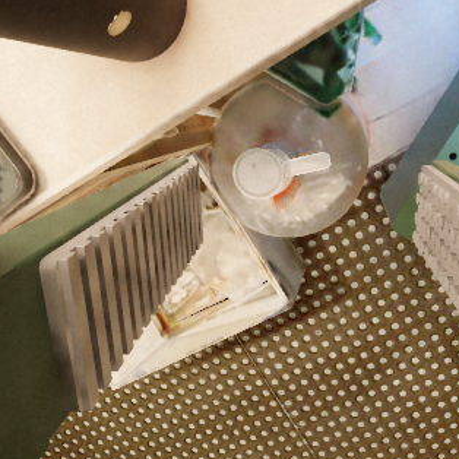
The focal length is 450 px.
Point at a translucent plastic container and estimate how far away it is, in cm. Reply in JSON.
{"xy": [269, 143], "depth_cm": 62.6}
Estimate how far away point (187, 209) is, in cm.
10.5
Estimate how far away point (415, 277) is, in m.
1.063
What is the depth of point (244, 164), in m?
0.481
